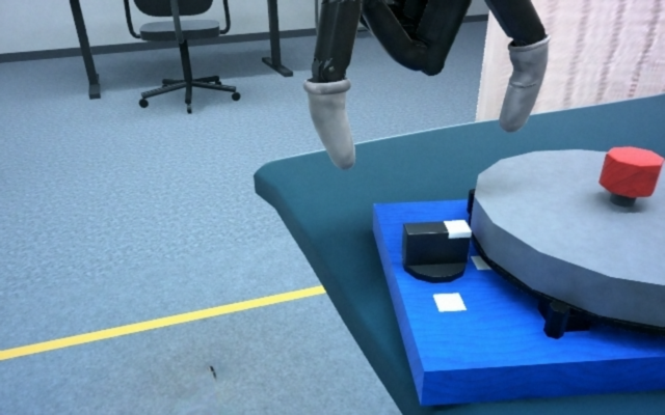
Query: Does the pan located at <508, 277> lie farther from the camera than the surface at <126, 321>?
Result: No.
Query: how far the surface at <377, 286> from the surface at <126, 321>
(Unit: meters)
Result: 1.28
Query: For this image, determine the depth of the surface at <377, 286>. (Unit: meters)
Result: 0.31
